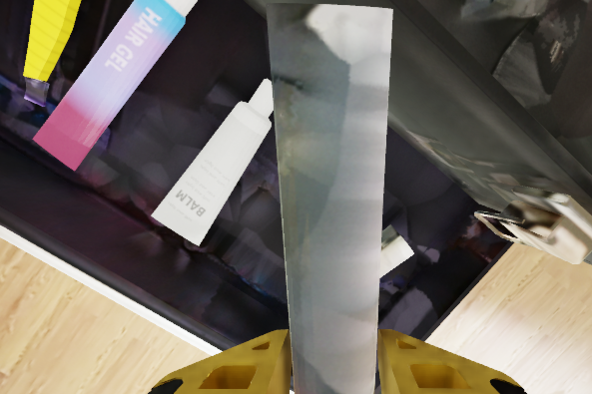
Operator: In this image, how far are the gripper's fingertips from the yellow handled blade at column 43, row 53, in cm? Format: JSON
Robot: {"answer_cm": 25.5}
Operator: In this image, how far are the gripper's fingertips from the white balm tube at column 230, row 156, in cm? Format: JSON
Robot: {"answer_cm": 14.4}
